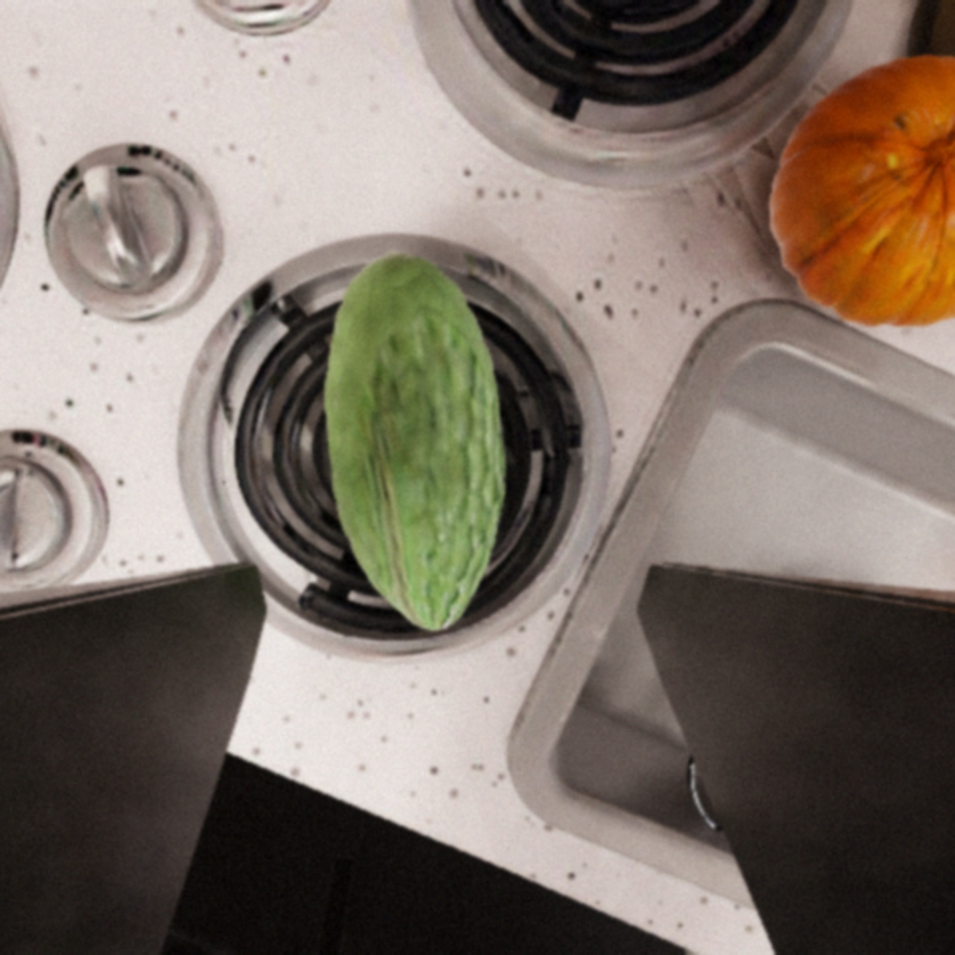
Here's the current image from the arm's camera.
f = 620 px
Query: gap between jaw tips and the green bitter melon?
(a) 3.8 cm
(b) 1.0 cm
(c) 2.4 cm
(d) 1.5 cm
Result: a
Query: How far the fingers are from the orange pumpkin located at <922, 180>?
(a) 8.6 cm
(b) 5.1 cm
(c) 14.8 cm
Result: c
Query: Is the dial located at <20, 526> on the gripper's line, within 5 cm?
(a) Yes
(b) No
Result: b
Query: Please estimate the fingertips' distance from the surface at <450, 146>.
(a) 91.1 cm
(b) 14.5 cm
(c) 26.8 cm
(d) 49.4 cm
Result: b
Query: how far r the fingers from the surface at <452, 20>
(a) 16.2 cm
(b) 9.1 cm
Result: a
